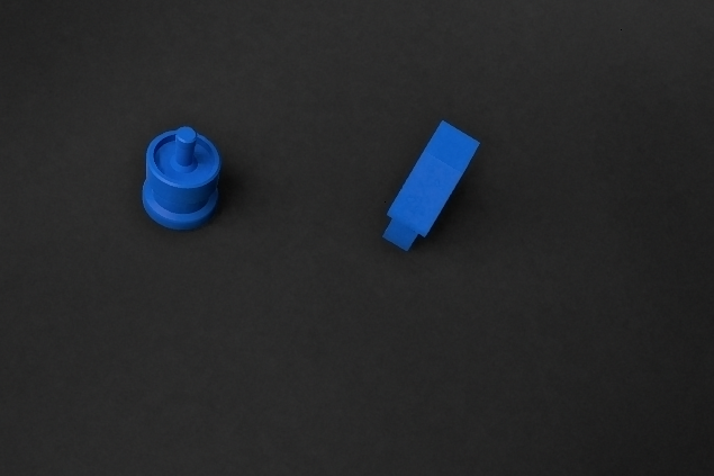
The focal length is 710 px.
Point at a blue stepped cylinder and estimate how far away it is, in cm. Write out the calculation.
Position in the image: (173, 188)
Endpoints: (146, 175), (217, 181)
Size in pixels = √((217 - 146)² + (181 - 175)²) = 71 px
Actual size ≈ 1.3 cm
Distance from the camera = focal length · actual size / size in pixels = 710 · 1.3 / 71 = 13.0 cm
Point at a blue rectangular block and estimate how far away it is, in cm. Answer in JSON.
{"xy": [427, 196], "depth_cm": 14.3}
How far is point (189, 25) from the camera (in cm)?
16.6
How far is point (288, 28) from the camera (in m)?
0.18
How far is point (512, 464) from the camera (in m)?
0.14
